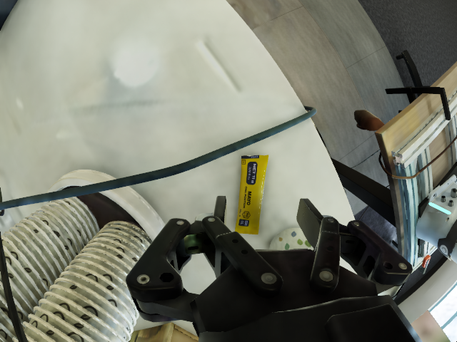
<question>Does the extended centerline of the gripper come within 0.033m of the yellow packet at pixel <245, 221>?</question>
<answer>No.</answer>
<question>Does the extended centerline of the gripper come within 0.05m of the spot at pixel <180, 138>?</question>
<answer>No.</answer>
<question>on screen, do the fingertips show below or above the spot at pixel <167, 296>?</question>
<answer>Above.</answer>
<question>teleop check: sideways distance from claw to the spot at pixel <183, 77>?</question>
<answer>0.077m left.</answer>
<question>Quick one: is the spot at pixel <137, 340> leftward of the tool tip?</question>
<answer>Yes.</answer>
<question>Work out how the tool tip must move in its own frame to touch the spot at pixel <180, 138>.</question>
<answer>0.083m left, 0.050m up, 0.056m forward.</answer>
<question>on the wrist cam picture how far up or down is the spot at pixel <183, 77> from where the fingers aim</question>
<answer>0.117m up.</answer>
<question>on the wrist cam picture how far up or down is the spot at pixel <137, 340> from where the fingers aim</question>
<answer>0.378m down.</answer>
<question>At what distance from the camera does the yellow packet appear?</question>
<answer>0.230m.</answer>
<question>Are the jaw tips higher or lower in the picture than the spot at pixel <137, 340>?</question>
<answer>Higher.</answer>
